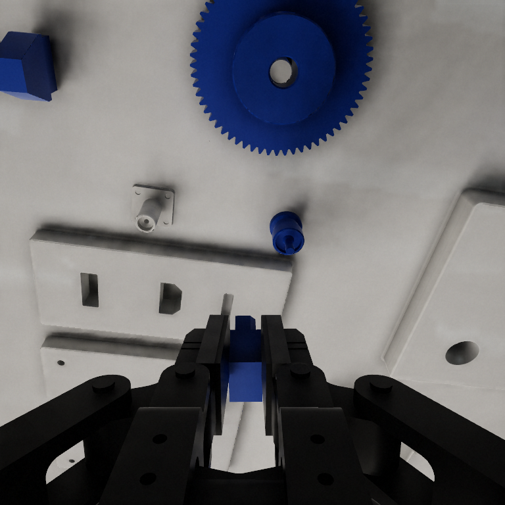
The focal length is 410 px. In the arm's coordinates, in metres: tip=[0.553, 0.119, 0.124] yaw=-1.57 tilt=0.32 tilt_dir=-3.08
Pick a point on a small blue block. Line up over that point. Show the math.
Small blue block: pixel (21, 50)
Where the gripper would land: (244, 252)
Error right in the image: about -0.068 m
Error up in the image: about 0.087 m
Image right, in the arm's axes = (cos(yaw), sin(yaw)) = (cos(-1.57), sin(-1.57)) = (0.001, -1.000)
Image up, in the arm's axes = (-sin(yaw), cos(yaw)) = (1.000, 0.001)
Move = error right * image right + error up * image up = -0.068 * (0.001, -1.000) + 0.087 * (1.000, 0.001) = (0.087, 0.068) m
New position = tip + move = (0.553, 0.119) + (0.087, 0.068) = (0.640, 0.187) m
Distance to move = sqrt(0.087^2 + 0.068^2) = 0.110 m
Lined up before the move (within 0.02 m)? 0.110 >= 0.02, so no
